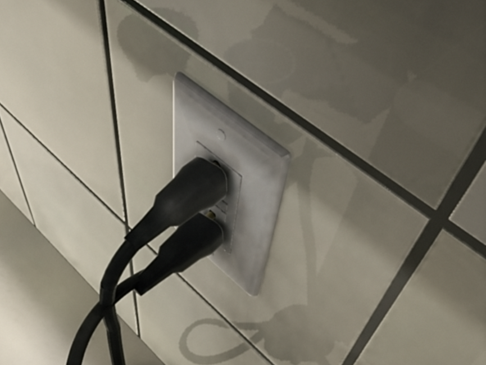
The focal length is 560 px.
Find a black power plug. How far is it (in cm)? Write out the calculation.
Position in the image: (168, 209)
Edges: (125, 240), (221, 168)
Size in pixels = sqrt((221 - 125)**2 + (240 - 168)**2) = 120 px
Physical size ~ 5.8 cm
Depth = focal length * physical size / size in pixels = 560 * 5.8 / 120 = 27.1 cm
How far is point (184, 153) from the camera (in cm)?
30.4
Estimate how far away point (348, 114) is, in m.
0.208
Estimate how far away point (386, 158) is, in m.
0.206
